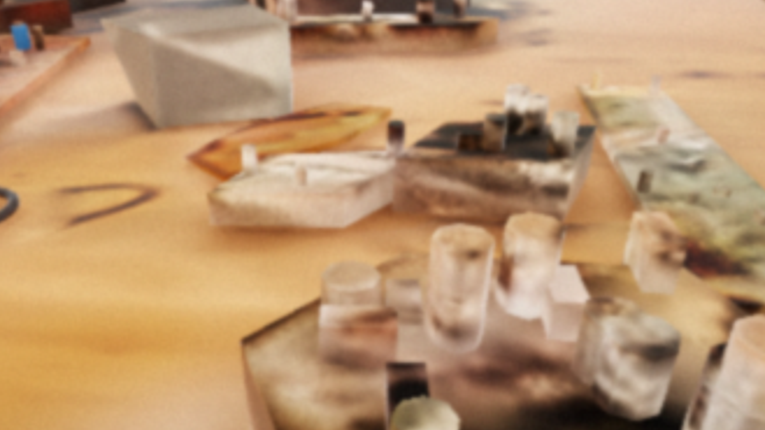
the pale grey block near (208,80) width (real) (centimeters): 6.1
farther from camera (the pale grey block near (208,80) vs the dark electronic component near (549,161)): pale grey block
